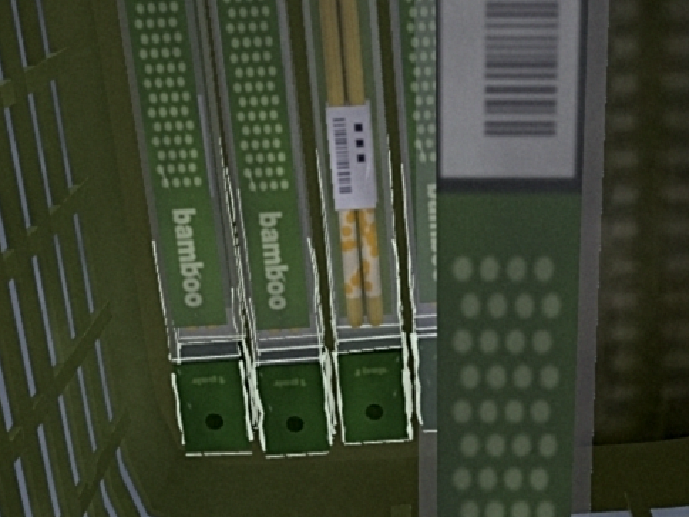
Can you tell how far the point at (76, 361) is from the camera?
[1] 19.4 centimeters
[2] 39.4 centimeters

2

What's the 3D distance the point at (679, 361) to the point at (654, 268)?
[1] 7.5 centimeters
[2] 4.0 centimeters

2

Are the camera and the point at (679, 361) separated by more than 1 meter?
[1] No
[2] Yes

1

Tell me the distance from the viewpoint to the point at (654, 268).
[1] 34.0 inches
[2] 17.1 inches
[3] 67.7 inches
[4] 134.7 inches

2

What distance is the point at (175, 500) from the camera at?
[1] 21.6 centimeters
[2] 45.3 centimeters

2

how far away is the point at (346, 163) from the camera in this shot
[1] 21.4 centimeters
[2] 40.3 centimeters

2

